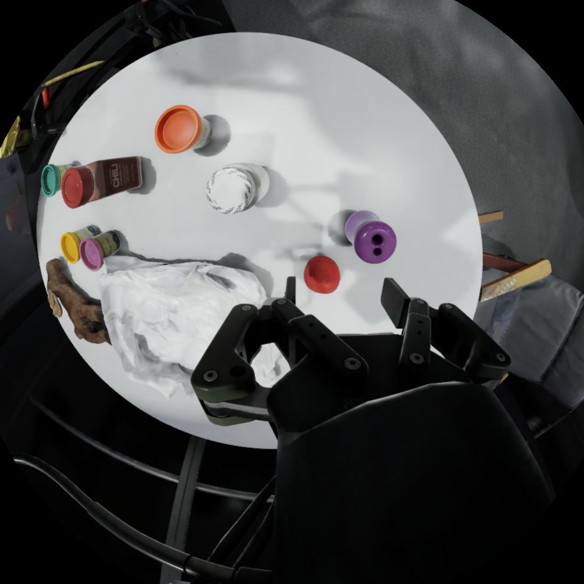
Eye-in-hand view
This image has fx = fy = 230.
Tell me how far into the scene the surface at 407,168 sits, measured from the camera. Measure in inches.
8.5
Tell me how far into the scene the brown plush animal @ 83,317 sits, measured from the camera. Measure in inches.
12.3
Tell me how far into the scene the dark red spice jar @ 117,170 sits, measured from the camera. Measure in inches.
7.0
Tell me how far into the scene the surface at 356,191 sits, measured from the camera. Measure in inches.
9.4
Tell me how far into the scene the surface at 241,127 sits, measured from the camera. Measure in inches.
8.0
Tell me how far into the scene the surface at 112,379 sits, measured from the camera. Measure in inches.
19.8
